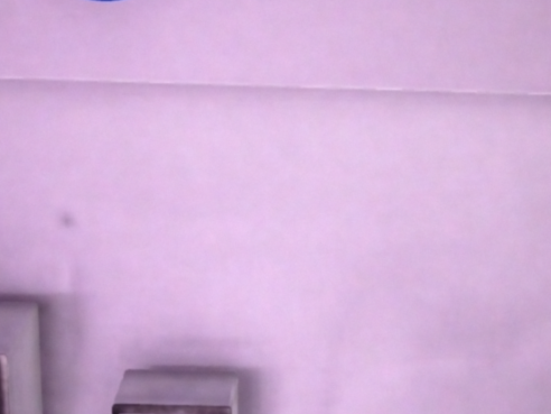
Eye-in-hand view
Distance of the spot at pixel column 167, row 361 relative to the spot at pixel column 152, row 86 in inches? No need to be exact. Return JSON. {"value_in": 2}
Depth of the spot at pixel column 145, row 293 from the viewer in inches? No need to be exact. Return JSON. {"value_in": 8}
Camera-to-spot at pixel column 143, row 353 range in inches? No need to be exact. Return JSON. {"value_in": 8}
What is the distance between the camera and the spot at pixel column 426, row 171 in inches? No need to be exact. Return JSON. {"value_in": 8}
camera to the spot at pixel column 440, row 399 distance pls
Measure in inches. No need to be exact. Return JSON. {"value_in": 8}
